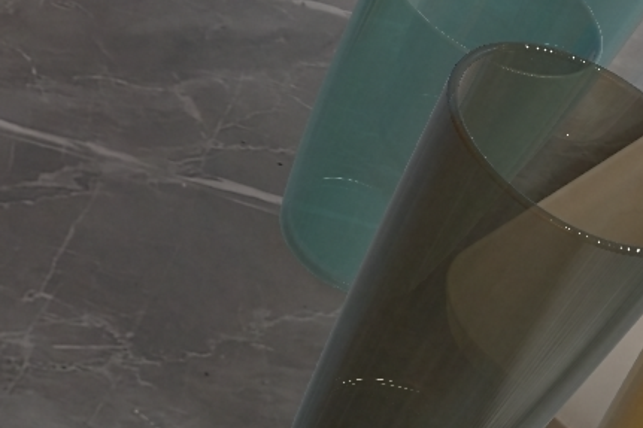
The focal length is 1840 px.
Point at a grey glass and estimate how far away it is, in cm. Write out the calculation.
Pixel: (582, 173)
Edges: (383, 216), (581, 385)
Span in the image = √((581 − 383)² + (385 − 216)²) = 260 px
Real span ≈ 7.3 cm
Depth = focal length × real span / span in the image = 1840 × 7.3 / 260 = 51.7 cm
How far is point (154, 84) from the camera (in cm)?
66.5
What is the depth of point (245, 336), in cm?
58.7
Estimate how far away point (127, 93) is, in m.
0.654
